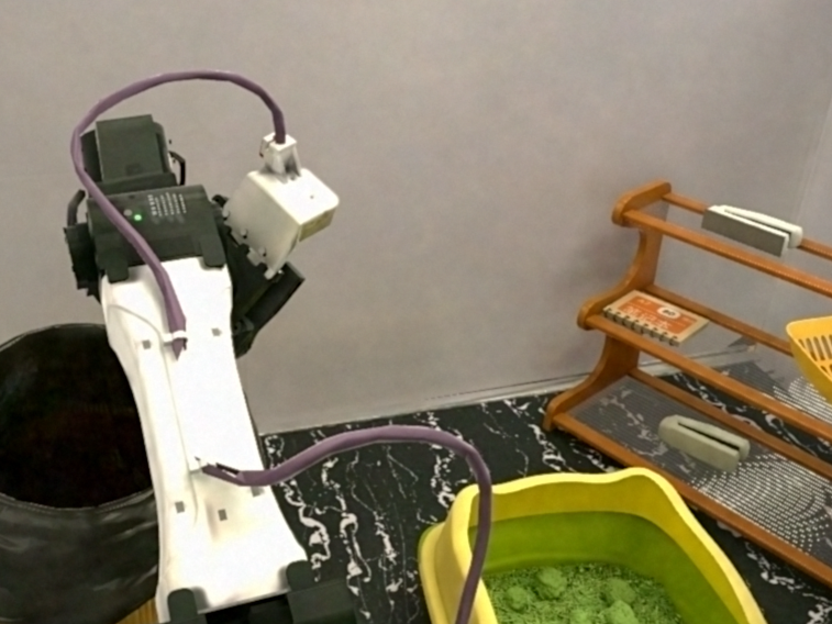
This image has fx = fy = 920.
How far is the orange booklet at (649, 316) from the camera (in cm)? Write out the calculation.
True size ~ 10.6 cm
Edges: (614, 302), (695, 335)
Size in the image = sqrt((695 - 614)**2 + (335 - 302)**2) = 87 px
Distance = focal length * true size / size in the image = 920 * 10.6 / 87 = 112.1 cm
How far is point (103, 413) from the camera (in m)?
0.920
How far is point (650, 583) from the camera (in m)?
0.940
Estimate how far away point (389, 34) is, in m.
1.018
